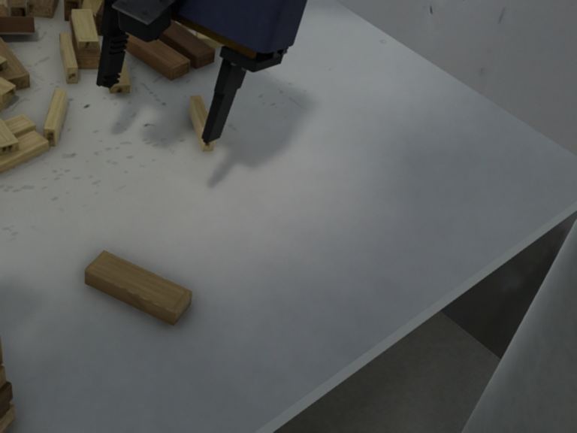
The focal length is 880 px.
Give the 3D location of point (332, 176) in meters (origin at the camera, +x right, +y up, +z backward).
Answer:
(0.034, 0.031, -0.684)

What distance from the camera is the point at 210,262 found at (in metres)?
0.595

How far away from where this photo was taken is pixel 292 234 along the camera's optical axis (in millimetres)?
629

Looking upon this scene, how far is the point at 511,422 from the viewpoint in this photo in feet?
1.230

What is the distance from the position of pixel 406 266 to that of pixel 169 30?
31.6 cm

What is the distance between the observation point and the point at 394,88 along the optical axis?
31.10 inches

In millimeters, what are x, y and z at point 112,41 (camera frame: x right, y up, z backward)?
(-119, 118, -592)

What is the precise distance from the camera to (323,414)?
2.537ft

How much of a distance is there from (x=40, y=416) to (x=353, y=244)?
0.250 metres

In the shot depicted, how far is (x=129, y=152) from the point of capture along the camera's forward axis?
66.6 cm

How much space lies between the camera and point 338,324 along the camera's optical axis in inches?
22.55

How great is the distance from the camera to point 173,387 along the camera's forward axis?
0.516 m

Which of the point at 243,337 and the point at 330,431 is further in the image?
the point at 330,431

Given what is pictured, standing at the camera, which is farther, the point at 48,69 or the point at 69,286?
the point at 48,69

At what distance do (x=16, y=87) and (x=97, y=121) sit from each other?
0.072 metres

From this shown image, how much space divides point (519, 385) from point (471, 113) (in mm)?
446

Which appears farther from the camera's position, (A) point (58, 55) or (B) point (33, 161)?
(A) point (58, 55)
